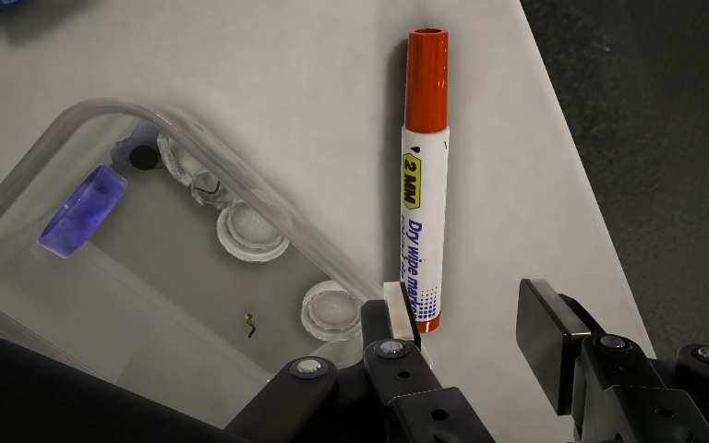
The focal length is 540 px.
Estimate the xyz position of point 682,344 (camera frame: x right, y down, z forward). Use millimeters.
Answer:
(891, 335, 1463)

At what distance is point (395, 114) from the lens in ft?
0.73

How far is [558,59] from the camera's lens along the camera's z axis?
1098 mm

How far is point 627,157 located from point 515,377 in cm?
107.0

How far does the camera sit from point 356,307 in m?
0.27

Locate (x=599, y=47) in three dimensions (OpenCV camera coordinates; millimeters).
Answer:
(495, -351, 1087)

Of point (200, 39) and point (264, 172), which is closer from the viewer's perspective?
point (200, 39)

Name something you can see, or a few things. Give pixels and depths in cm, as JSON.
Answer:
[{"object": "black disc", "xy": [149, 158], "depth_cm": 21.8}]

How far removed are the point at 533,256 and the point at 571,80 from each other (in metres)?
0.98

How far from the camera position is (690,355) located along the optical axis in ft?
0.36

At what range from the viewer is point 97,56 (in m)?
0.21

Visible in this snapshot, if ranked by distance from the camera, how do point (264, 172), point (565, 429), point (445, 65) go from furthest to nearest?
point (565, 429)
point (264, 172)
point (445, 65)

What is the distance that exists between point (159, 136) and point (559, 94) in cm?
107.8

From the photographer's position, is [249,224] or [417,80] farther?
[249,224]

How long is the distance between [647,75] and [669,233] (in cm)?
40.6

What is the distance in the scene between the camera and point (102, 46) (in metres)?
0.21

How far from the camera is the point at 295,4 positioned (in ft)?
0.67

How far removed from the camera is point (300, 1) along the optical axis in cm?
20.2
